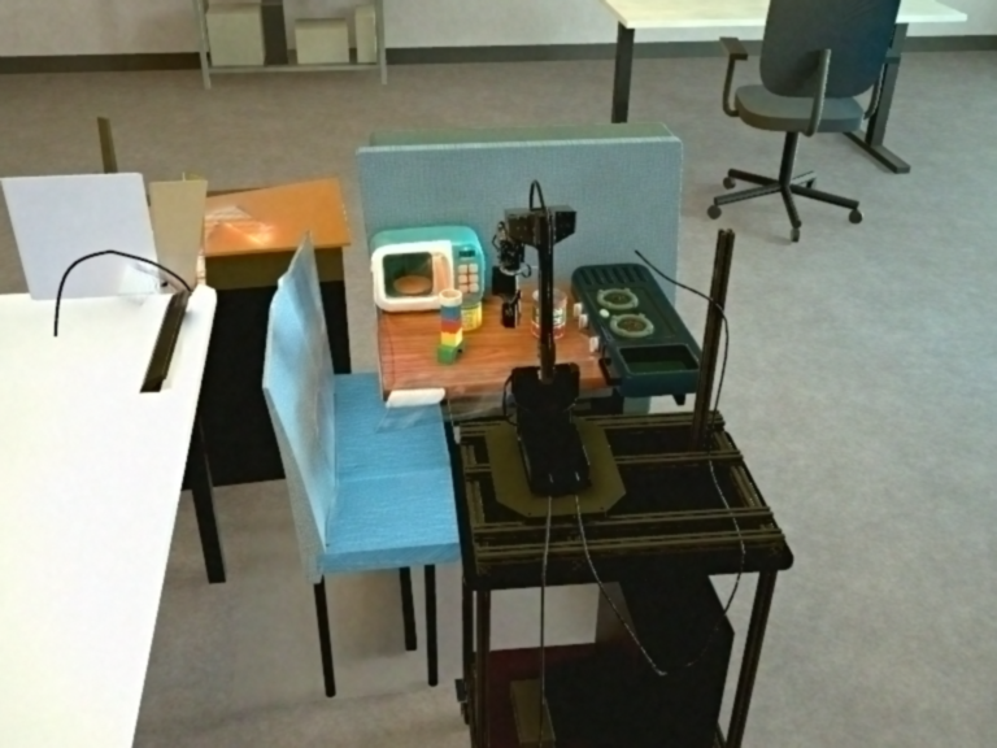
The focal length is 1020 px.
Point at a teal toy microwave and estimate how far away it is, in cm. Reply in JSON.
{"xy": [436, 252], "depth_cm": 205.6}
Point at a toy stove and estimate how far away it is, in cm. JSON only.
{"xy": [647, 347], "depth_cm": 192.0}
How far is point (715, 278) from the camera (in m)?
1.525
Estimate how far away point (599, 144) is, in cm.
208.9
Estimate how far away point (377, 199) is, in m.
2.084
